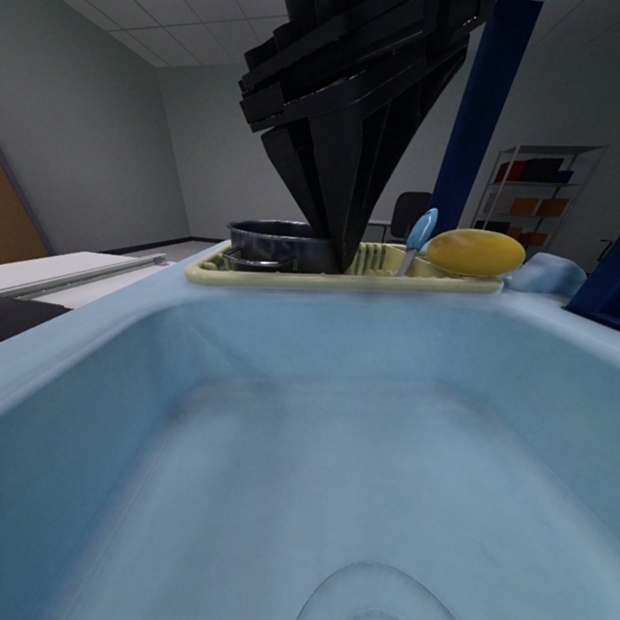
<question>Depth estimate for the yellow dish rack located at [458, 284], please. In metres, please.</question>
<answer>0.110 meters</answer>
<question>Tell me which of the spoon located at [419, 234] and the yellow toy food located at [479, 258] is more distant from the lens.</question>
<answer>The spoon</answer>
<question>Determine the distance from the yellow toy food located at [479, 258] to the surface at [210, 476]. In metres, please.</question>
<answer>0.169 meters</answer>
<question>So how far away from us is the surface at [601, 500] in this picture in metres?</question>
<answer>0.068 meters</answer>
